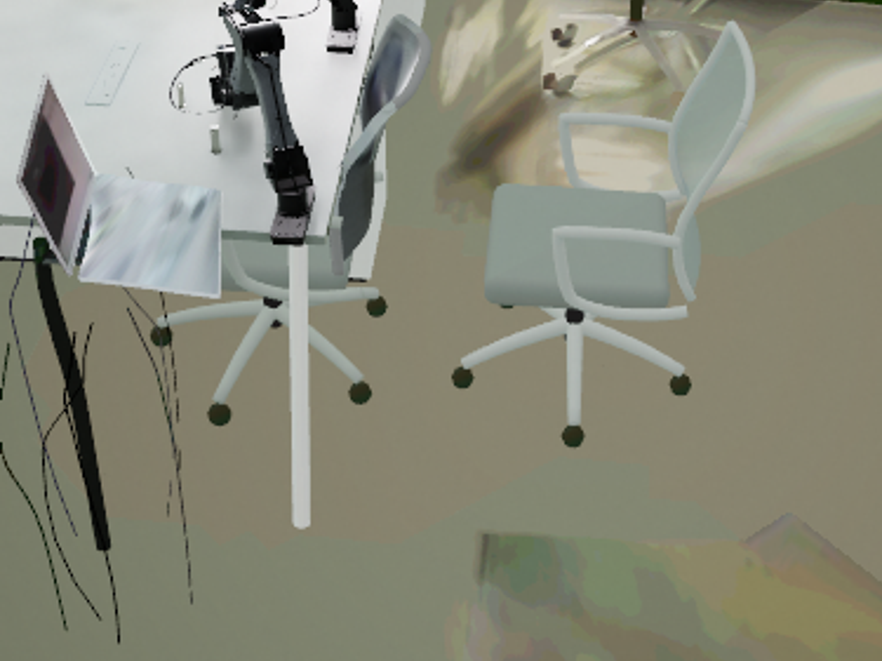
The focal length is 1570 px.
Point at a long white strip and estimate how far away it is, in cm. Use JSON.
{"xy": [118, 64], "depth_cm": 378.9}
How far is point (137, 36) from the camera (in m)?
3.904
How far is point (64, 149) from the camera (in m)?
2.967
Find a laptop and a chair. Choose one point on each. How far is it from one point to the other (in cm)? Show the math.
Laptop: at (186, 262), depth ≈ 296.5 cm
Chair: at (330, 269), depth ≈ 372.8 cm
Difference across the image ≈ 14.0 cm
Depth difference = 372.8 - 296.5 = 76.3 cm
Distance = sqrt(difference across the image^2 + depth difference^2) = sqrt(14.0^2 + 76.3^2) = 77.6 cm
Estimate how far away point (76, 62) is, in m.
3.791
